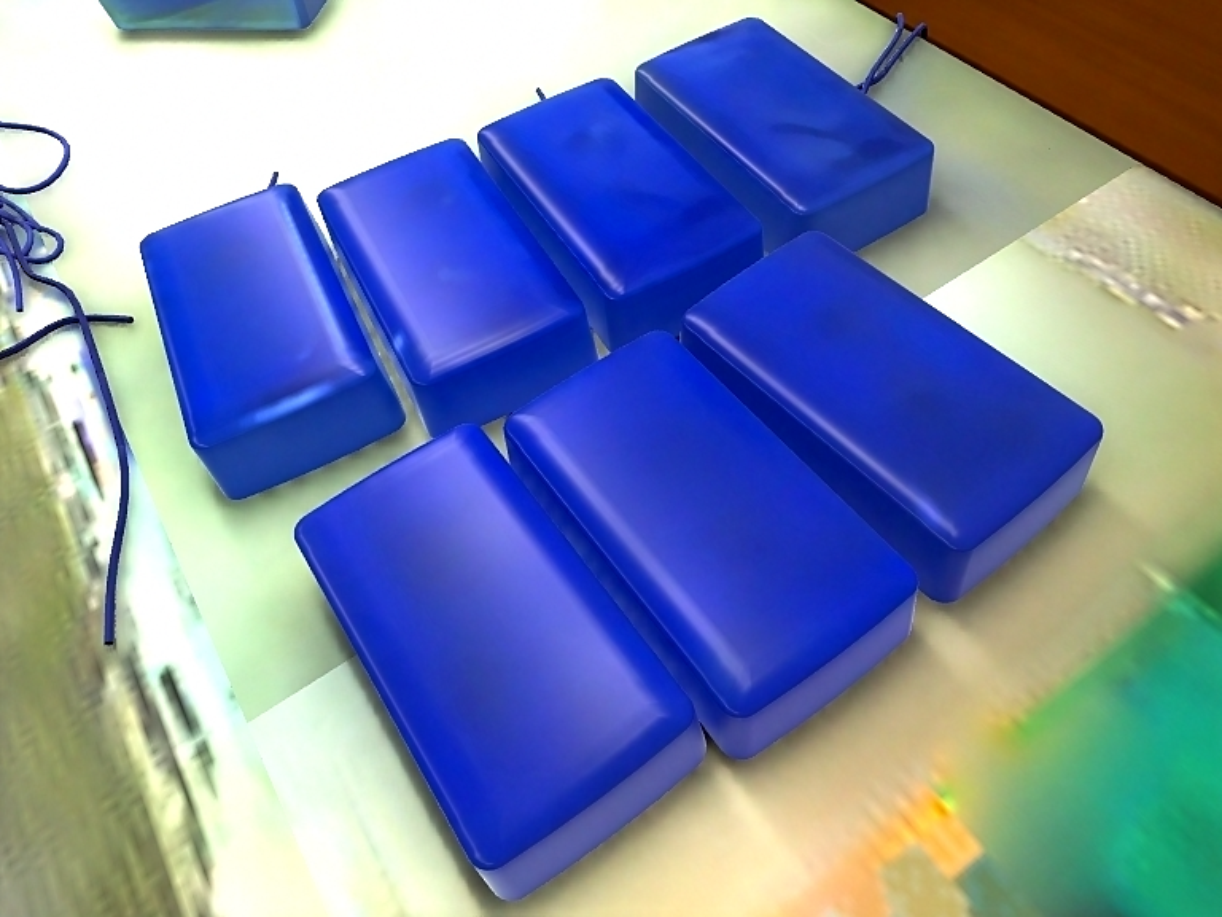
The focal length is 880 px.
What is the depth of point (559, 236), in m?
0.365
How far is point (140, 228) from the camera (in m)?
0.448
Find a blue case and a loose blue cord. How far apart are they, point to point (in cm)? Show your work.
Blue case: at (474, 640), depth ≈ 26.5 cm
Loose blue cord: at (113, 572), depth ≈ 32.9 cm
Gap in the image plane ≈ 14.6 cm
Depth gap = 32.9 - 26.5 = 6.4 cm
Total distance = sqrt(gap in the image plane^2 + depth gap^2) = sqrt(14.6^2 + 6.4^2) = 15.9 cm
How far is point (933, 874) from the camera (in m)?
0.248
